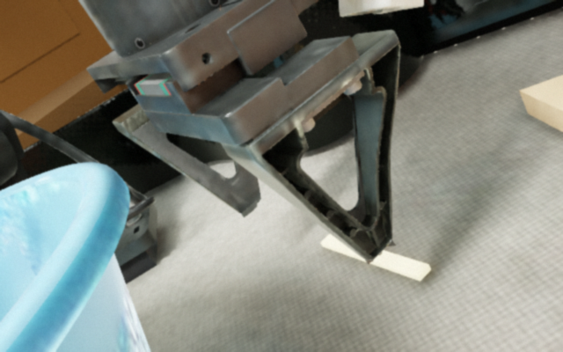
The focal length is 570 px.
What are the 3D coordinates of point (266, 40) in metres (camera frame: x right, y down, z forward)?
(-0.004, -0.041, 0.171)

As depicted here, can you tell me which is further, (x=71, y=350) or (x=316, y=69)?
(x=316, y=69)

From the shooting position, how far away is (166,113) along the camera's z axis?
18.4 centimetres

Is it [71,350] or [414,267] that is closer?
[71,350]

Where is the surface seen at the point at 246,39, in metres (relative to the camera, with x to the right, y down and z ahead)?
(-0.010, -0.040, 0.167)

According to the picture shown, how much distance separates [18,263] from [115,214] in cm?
12.6

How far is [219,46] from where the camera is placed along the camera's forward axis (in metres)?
0.164

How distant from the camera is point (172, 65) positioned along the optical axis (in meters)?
0.159

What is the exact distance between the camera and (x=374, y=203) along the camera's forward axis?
200 mm

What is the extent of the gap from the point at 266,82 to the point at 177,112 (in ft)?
0.111

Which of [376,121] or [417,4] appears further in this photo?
[417,4]

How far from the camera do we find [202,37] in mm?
161

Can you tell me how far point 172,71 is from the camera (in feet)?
0.526

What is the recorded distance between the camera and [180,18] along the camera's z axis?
0.598ft

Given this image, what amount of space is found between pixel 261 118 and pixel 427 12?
326mm

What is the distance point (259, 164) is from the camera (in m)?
0.157

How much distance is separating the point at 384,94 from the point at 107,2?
0.094 m
